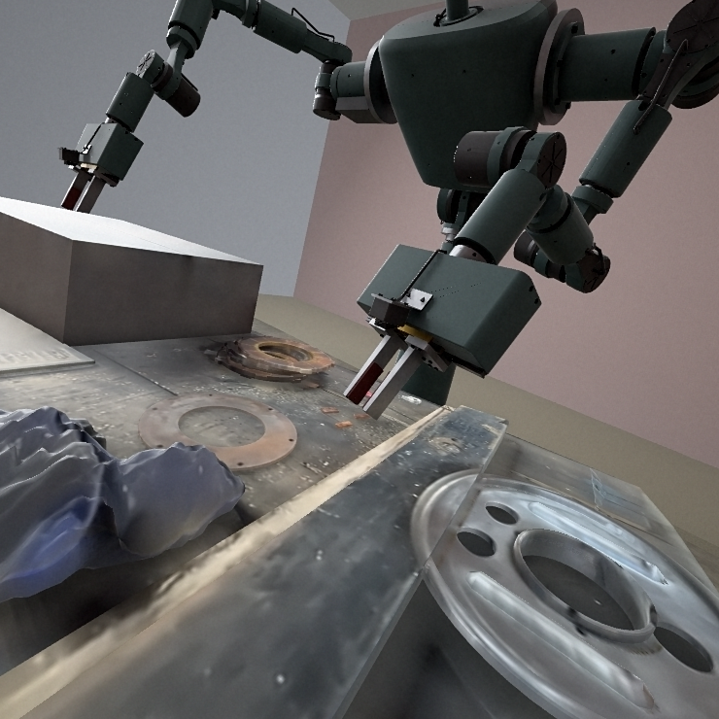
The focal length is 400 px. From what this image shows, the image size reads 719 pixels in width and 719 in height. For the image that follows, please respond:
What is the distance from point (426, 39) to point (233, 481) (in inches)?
33.30

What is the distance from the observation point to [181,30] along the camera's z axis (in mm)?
731

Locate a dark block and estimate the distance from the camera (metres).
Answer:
(86, 304), 0.356 metres

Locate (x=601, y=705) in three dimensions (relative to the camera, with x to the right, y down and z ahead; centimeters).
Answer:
(8.5, 12.1, 14.2)

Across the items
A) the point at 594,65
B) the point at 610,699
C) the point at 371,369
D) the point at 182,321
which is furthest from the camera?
the point at 594,65

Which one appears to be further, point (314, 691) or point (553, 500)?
point (553, 500)

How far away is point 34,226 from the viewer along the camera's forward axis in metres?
0.357

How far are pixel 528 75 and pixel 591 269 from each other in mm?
381

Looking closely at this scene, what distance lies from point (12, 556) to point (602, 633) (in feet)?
0.758

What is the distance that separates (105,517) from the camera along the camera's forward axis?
0.521 feet

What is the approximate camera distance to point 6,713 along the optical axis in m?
0.102

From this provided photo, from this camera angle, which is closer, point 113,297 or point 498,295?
point 498,295

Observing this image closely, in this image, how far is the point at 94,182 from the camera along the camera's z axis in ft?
2.199

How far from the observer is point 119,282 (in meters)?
0.373

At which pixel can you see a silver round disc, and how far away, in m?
[565,668], 0.153 m

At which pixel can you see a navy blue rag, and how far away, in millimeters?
[148,494], 185 millimeters

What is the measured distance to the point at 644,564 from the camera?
0.735 feet

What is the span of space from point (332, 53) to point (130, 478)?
113.9 centimetres

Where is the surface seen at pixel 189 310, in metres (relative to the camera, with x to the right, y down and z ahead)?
(-0.190, -0.055, 0.451)

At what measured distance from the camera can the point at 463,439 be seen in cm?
33.0

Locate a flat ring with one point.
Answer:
(253, 455)
